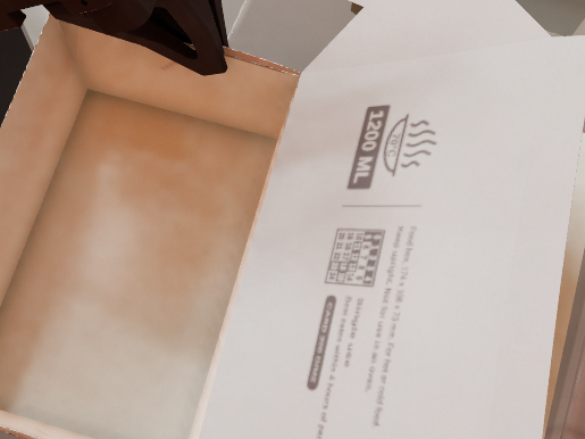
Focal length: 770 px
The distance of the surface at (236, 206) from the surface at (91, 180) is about 76 mm.
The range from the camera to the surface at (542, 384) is 230 mm.
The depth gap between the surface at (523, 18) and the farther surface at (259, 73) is 63 mm.
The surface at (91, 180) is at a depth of 387 mm.
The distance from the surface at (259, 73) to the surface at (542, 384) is 185 mm.
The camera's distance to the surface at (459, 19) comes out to 300 mm.
